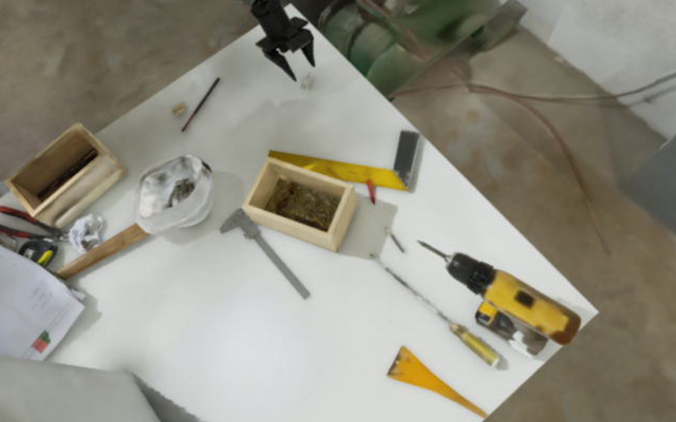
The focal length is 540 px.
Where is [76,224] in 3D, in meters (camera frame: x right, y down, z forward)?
(-0.523, 0.022, 1.104)

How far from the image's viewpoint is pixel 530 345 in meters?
0.890

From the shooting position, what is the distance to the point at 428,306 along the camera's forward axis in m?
0.976

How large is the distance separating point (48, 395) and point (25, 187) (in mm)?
554

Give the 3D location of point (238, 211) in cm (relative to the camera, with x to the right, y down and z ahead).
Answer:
(-20.0, -0.2, 109.4)

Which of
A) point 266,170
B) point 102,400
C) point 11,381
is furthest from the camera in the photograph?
point 266,170

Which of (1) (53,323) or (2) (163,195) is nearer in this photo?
(1) (53,323)

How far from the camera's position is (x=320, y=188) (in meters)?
1.046

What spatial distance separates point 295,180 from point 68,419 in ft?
1.766

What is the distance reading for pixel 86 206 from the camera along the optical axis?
1.140 m

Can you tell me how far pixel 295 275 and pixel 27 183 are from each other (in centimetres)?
58.5

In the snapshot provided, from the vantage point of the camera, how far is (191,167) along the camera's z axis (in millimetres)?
1106

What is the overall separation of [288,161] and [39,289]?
527 millimetres

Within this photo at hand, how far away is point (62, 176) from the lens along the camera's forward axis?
1.160m

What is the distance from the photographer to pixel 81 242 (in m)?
1.091

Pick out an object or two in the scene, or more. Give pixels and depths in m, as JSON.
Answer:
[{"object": "white paper sheets", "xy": [8, 306], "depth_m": 1.050}, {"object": "yellow cordless drill", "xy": [500, 309], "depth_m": 0.802}, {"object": "try square", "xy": [329, 169], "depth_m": 1.099}, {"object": "wooden handle", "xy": [107, 246], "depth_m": 1.079}]

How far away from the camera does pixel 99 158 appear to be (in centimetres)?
107.5

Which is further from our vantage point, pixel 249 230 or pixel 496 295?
pixel 249 230
